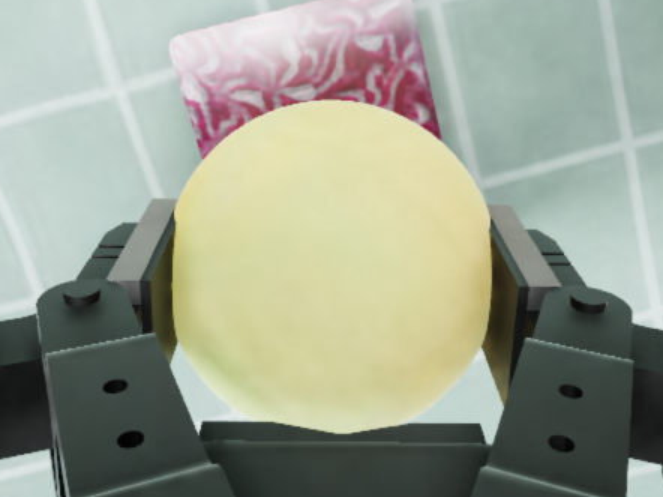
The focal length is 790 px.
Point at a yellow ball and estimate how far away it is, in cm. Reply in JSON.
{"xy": [371, 281], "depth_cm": 12.0}
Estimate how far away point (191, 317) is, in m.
0.129
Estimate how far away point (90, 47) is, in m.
0.183
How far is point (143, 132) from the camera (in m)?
0.189
